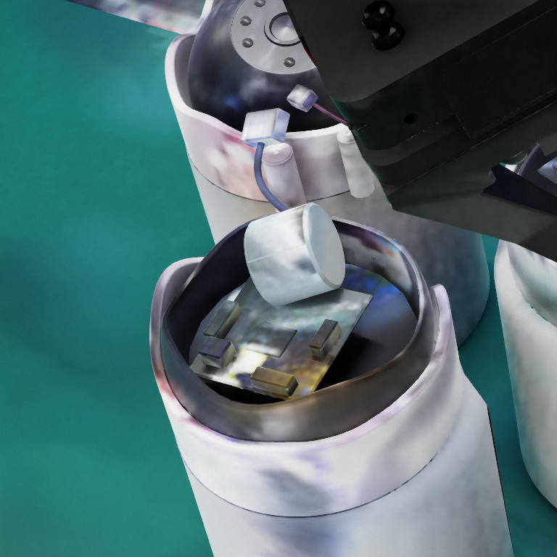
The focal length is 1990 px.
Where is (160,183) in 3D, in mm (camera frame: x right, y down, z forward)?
(-47, -37, 788)

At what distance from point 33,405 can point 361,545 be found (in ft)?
0.67

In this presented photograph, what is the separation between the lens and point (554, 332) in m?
0.57

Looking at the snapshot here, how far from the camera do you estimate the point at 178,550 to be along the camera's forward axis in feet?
2.17

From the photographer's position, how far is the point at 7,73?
85.6 centimetres

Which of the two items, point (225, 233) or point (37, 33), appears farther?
point (37, 33)

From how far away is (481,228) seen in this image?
0.38 m

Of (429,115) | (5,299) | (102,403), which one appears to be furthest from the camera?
(5,299)

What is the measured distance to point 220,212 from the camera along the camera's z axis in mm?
654

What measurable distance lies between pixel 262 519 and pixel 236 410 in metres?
0.04

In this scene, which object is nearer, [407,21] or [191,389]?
[407,21]

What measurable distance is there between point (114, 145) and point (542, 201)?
441mm

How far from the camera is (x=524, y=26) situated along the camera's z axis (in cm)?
32.7

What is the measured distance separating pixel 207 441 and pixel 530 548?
0.479ft

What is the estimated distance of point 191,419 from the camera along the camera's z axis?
539 mm

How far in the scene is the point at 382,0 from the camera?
1.122 ft

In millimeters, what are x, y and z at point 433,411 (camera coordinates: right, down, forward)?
(42, 36, 539)

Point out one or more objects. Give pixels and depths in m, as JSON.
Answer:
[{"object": "shell", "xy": [358, 323], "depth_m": 0.557}]
